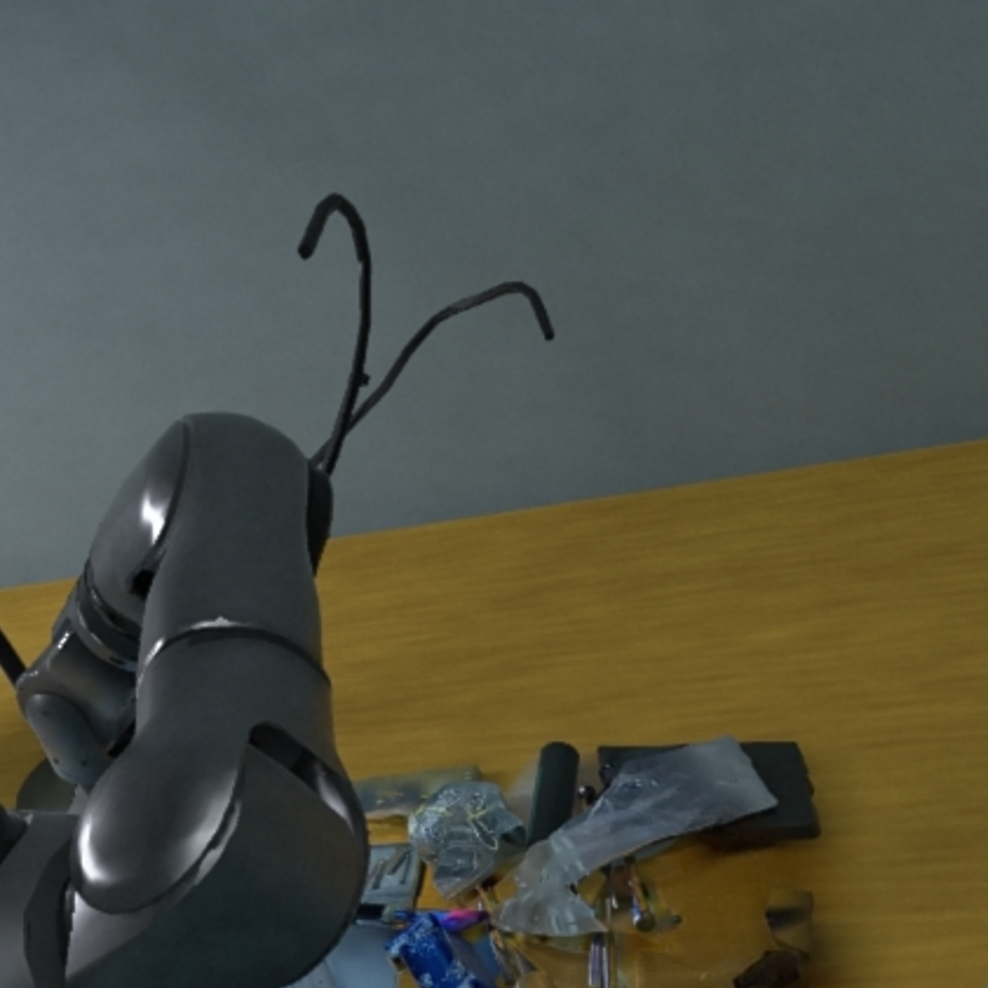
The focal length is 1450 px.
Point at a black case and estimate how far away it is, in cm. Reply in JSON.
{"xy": [787, 789], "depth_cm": 84.5}
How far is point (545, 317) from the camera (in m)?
0.706
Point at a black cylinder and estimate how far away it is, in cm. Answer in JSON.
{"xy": [545, 801], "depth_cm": 87.0}
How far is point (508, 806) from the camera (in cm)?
90.8
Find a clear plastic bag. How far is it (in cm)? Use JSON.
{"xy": [463, 834], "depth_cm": 87.7}
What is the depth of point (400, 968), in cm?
82.6
